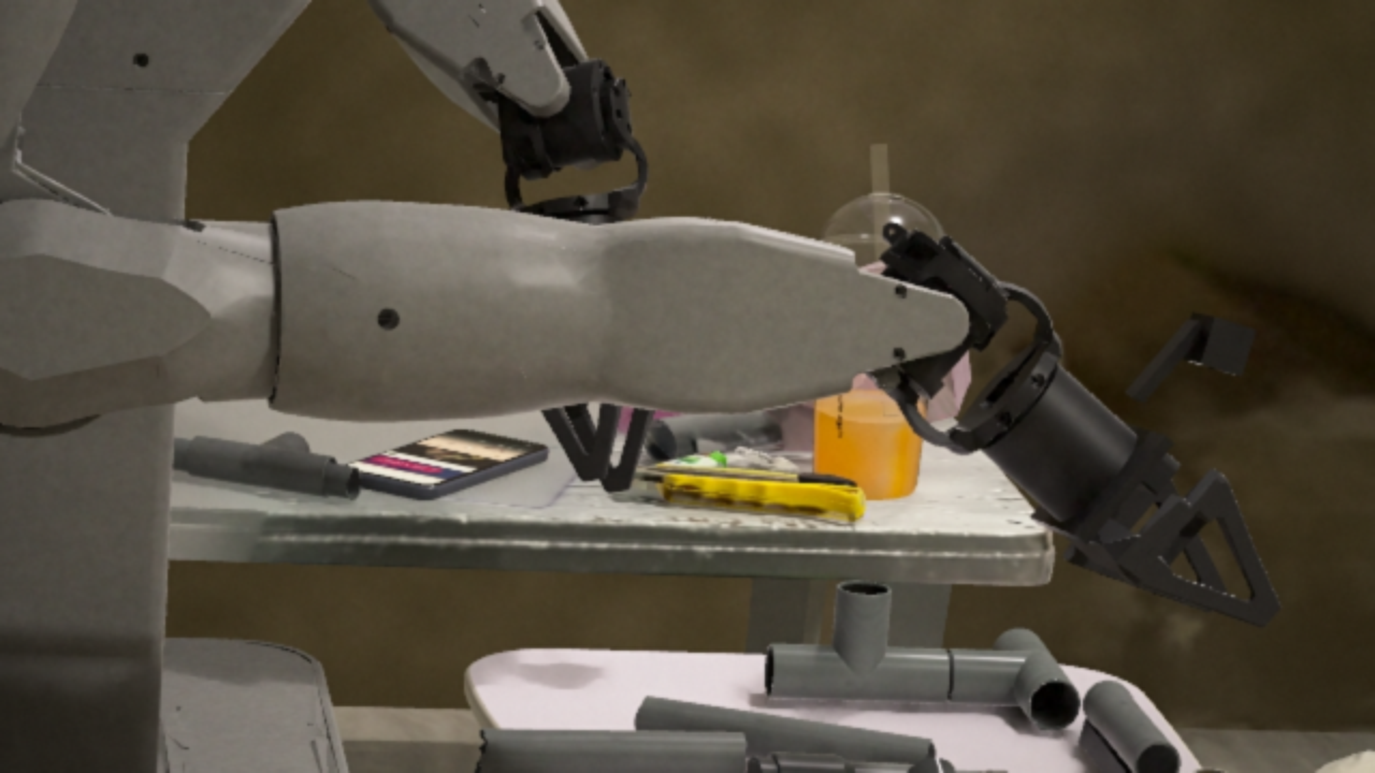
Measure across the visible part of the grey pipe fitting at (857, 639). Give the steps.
Physical size ≈ 6.9 cm
Edges: (856, 701), (859, 582)
Apparent size = √((859 - 856)² + (701 - 582)²) = 119 px
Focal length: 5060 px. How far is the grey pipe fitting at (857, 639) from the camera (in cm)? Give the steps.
Depth = focal length · physical size / apparent size = 5060 · 6.9 / 119 = 293.4 cm
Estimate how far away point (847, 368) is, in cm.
241.8
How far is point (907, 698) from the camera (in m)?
2.894
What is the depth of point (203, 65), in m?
2.569
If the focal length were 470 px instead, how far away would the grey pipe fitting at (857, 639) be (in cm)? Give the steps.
Depth = focal length · physical size / apparent size = 470 · 6.9 / 119 = 27.3 cm
